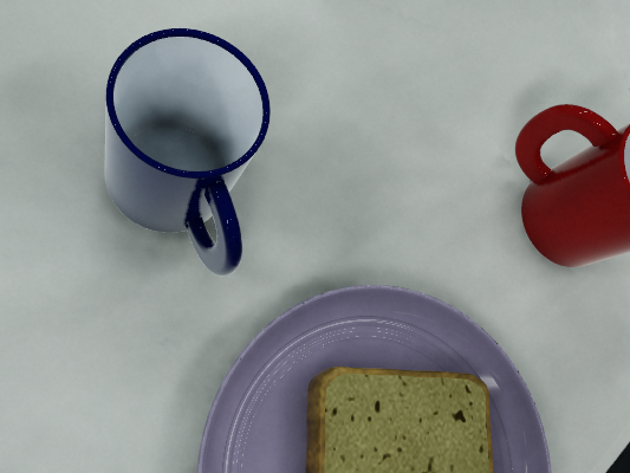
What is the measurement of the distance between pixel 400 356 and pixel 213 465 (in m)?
0.123

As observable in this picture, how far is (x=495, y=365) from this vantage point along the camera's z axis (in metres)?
0.387

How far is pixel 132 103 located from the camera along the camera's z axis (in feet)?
1.092

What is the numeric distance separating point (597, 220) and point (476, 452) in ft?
0.490

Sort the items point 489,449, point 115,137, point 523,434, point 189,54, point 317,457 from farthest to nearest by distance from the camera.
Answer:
1. point 523,434
2. point 489,449
3. point 317,457
4. point 189,54
5. point 115,137

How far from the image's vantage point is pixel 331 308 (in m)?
0.367

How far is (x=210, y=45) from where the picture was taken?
300 millimetres

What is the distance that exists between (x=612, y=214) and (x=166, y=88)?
255mm

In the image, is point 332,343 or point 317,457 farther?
point 332,343

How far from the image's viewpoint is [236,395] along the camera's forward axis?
0.340 meters

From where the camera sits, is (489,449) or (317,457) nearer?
(317,457)

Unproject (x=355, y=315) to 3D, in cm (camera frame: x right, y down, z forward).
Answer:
(2.3, 4.5, 37.5)

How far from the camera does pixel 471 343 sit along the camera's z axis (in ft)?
1.273

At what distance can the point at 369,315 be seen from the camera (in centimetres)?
37.8

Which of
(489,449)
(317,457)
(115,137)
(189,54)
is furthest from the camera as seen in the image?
(489,449)

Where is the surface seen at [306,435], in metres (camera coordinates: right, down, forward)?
(-0.005, 0.107, 0.354)

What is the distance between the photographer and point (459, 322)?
383 millimetres

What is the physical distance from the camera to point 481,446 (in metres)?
0.358

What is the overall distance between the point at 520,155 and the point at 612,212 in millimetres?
76

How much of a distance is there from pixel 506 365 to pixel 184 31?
25.4 cm

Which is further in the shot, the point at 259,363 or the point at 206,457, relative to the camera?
the point at 259,363

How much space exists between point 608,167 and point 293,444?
230 millimetres

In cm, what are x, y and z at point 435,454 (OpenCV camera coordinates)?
(6.4, 11.6, 34.9)
